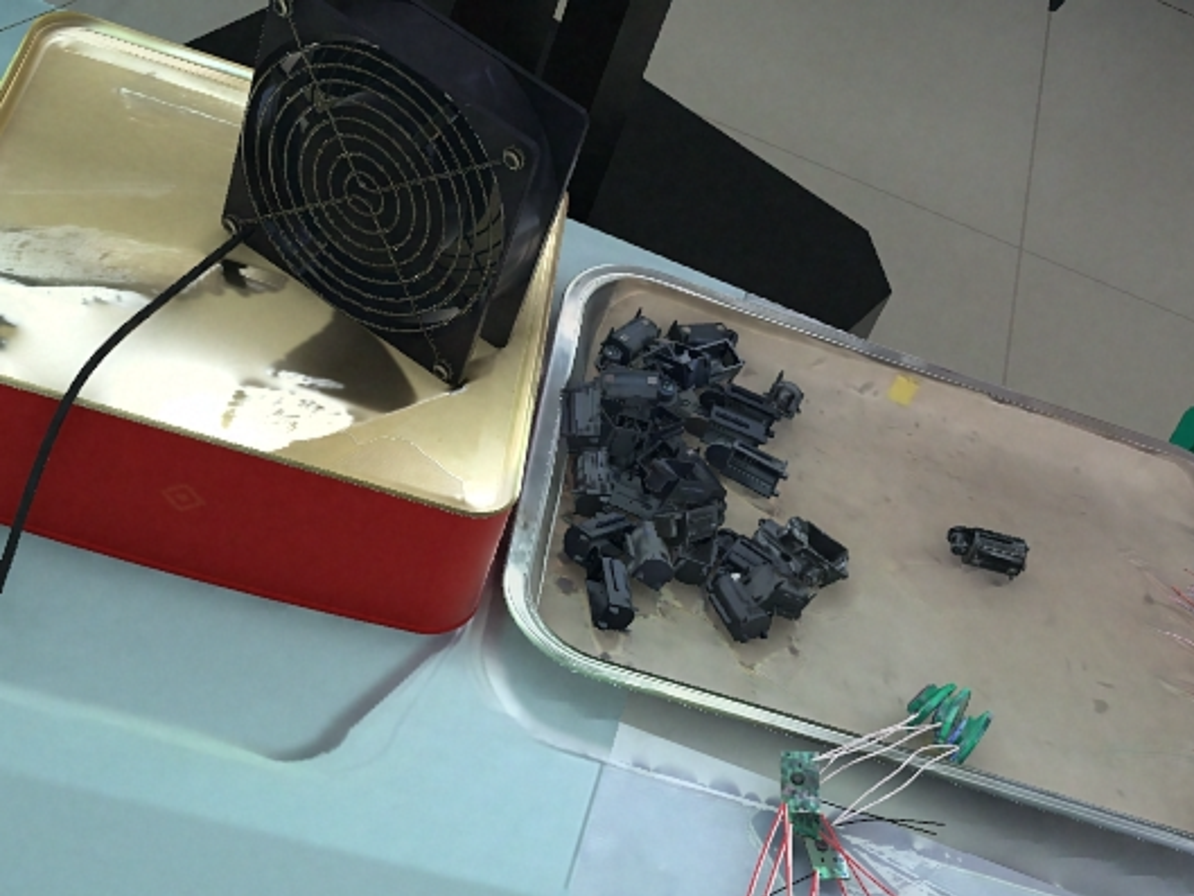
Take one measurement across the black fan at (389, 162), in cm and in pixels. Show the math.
Real size ≈ 12.7 cm
Edges: (253, 73), (539, 261)
Size in the image = √((539 - 253)² + (261 - 73)²) = 342 px
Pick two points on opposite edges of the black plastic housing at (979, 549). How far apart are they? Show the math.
Real size ≈ 3.5 cm
Edges: (950, 542), (1024, 561)
Size in the image = √((1024 - 950)² + (561 - 542)²) = 76 px
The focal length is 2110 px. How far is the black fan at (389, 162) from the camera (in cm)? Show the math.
Distance from the camera = focal length × real size / size in the image = 2110 × 12.7 / 342 = 78.4 cm
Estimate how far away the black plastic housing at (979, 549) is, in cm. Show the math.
Distance from the camera = focal length × real size / size in the image = 2110 × 3.5 / 76 = 97.2 cm
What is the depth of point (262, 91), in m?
0.800
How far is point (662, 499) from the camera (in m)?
0.884
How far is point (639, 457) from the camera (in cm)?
89.5
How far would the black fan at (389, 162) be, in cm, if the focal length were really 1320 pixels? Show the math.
Distance from the camera = focal length × real size / size in the image = 1320 × 12.7 / 342 = 49.0 cm
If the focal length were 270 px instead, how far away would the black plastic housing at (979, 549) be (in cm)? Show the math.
Distance from the camera = focal length × real size / size in the image = 270 × 3.5 / 76 = 12.4 cm
